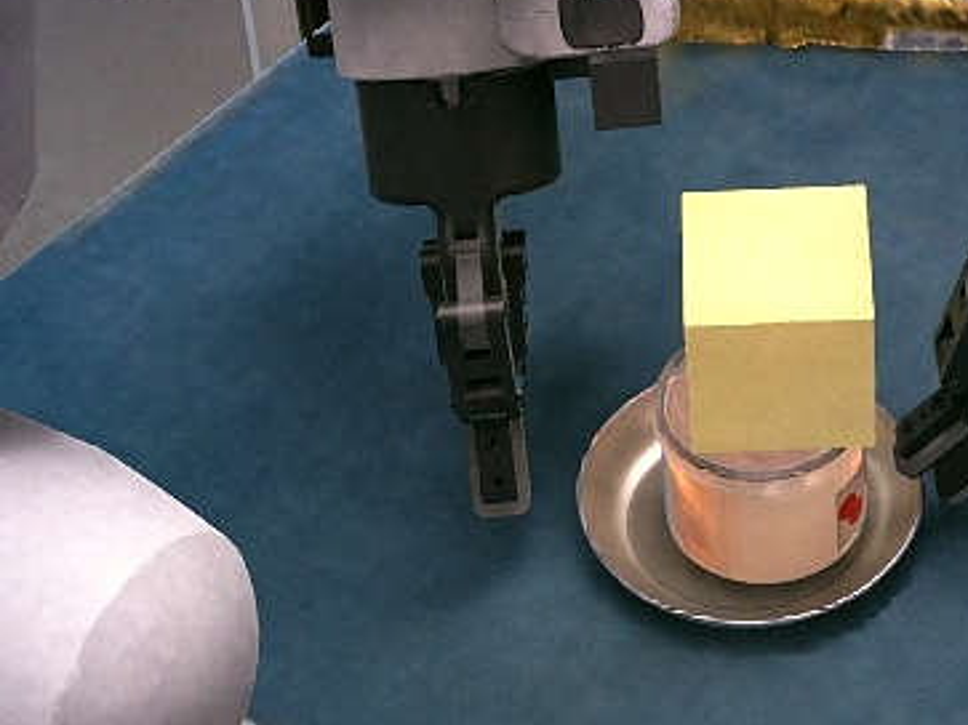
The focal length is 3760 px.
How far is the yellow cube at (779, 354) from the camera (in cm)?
141.2
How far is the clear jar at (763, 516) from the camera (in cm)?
146.6
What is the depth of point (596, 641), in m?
1.445
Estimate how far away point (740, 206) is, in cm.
140.5
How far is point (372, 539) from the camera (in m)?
1.486
